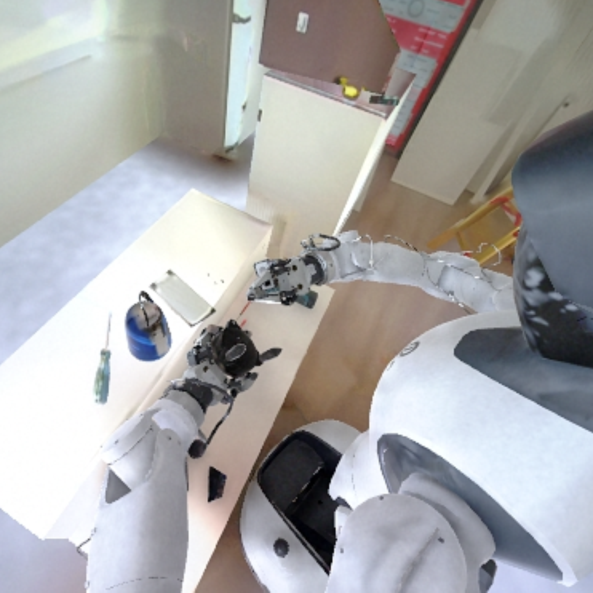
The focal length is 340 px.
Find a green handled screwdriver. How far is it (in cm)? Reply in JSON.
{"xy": [99, 400], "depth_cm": 66.6}
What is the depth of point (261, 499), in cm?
115.5
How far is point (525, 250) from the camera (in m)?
0.294
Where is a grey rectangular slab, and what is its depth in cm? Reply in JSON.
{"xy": [175, 294], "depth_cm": 85.2}
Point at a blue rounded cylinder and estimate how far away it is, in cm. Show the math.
Position in the image: (143, 333)
Edge pixels: (125, 330), (167, 322)
Span in the image = √((167 − 125)² + (330 − 322)²) = 43 px
True span ≈ 8.4 cm
Distance = focal length × true span / span in the image = 340 × 8.4 / 43 = 66.4 cm
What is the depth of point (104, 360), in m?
0.720
